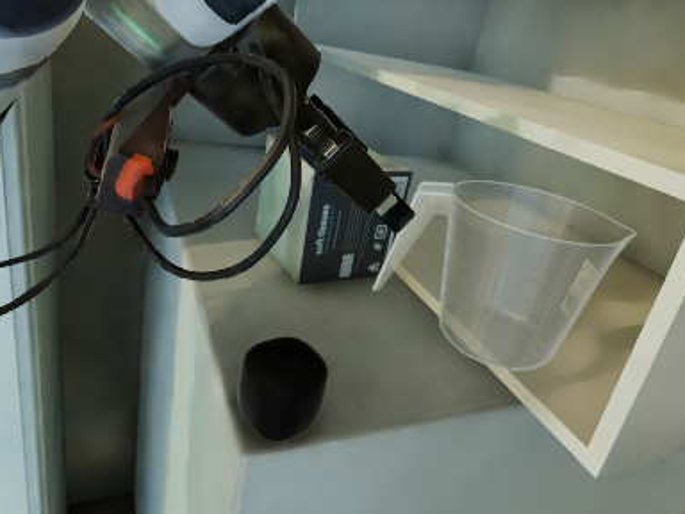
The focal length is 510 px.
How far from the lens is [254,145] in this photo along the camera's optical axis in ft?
3.10

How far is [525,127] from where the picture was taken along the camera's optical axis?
374mm

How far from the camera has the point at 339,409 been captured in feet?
1.14

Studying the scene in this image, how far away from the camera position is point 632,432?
1.045ft

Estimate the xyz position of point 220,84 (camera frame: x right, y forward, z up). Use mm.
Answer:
(-68, 287, 98)

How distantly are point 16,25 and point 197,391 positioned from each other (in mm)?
323

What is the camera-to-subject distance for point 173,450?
1.916 ft

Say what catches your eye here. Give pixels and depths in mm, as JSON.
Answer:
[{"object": "clear plastic container", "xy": [493, 318], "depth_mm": 368}]

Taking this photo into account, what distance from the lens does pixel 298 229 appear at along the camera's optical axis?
0.48 m

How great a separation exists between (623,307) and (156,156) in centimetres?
50.1

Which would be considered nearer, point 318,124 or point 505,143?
point 318,124

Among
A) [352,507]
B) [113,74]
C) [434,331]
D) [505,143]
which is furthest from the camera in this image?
[505,143]

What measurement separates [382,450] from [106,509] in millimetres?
1067

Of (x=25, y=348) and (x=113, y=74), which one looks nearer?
(x=25, y=348)

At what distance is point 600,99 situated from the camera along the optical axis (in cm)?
73.1

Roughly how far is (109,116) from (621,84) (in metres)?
0.68

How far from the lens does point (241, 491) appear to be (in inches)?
12.24

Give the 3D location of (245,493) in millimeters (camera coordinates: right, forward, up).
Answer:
(-57, 312, -141)
